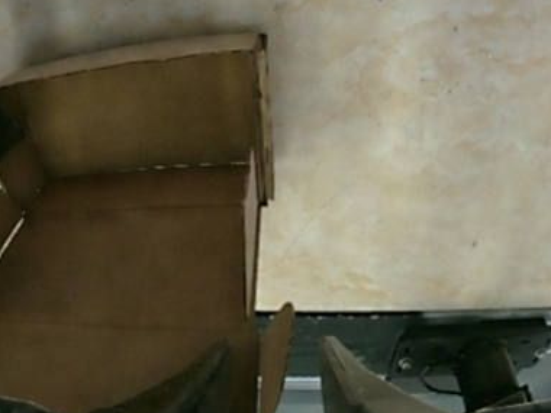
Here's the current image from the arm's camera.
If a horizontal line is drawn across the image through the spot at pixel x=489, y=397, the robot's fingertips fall above it.
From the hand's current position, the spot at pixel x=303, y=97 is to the right.
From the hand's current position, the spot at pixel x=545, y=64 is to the right.
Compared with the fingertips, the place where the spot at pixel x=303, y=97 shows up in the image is higher.
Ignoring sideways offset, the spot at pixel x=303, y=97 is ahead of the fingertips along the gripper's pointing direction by 16.6 cm.
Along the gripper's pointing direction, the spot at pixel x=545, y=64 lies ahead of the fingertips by 16.5 cm.
